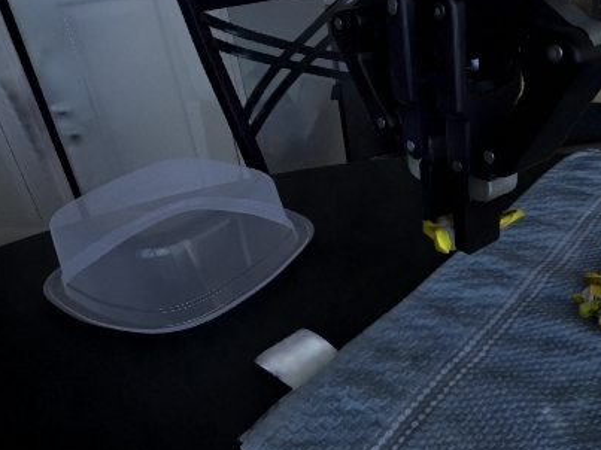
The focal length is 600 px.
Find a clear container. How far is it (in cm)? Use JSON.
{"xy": [185, 230], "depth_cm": 38.6}
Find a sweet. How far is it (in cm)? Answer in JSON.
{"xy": [437, 230], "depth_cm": 24.8}
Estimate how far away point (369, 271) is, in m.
0.425
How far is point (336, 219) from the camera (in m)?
0.500
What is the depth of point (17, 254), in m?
0.510
